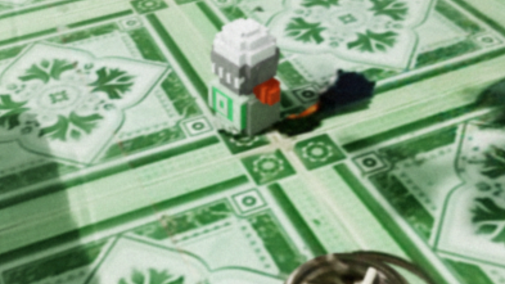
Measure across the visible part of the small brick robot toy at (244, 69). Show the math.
Physical size: about 9.5 cm
Opposite edges: (244, 19), (244, 132)
Size in the image = 132 - 19 = 113 px
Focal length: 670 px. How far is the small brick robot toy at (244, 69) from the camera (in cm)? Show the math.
Depth = focal length * physical size / size in the image = 670 * 9.5 / 113 = 56.3 cm
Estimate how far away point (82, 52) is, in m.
0.674
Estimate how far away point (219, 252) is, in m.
0.477
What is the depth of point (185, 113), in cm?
59.5
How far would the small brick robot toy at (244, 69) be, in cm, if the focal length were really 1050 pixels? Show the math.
Depth = focal length * physical size / size in the image = 1050 * 9.5 / 113 = 88.3 cm
